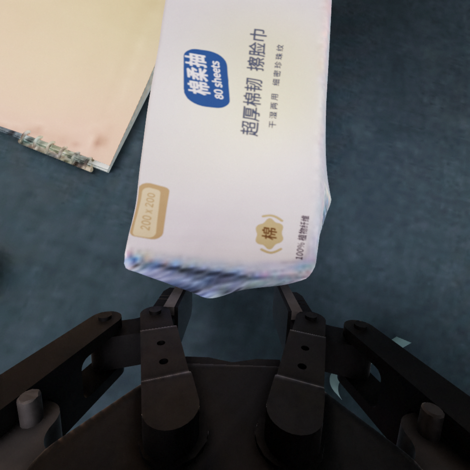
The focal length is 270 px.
[INFO] fingertip-nearest of pixel (193,17), pixel (273,59): pixel (273,59)
[INFO] wrist-cam vertical offset from the gripper axis to pixel (159,22) (cm): 20.6 up
[INFO] pixel (159,22) horizontal offset from tool tip (cm): 6.7 left
[INFO] pixel (159,22) along-axis distance ahead of gripper (cm): 12.9
